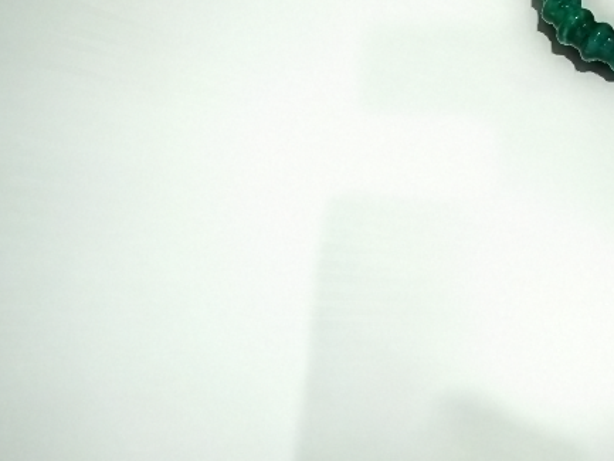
depth at the point at <539, 54>: 235 millimeters.
depth of the point at <366, 407>: 207 millimeters.
larger camera distance the point at <203, 186> or the point at <549, 385>: The point at <203, 186>.
the point at <539, 240> camera distance: 214 millimeters.
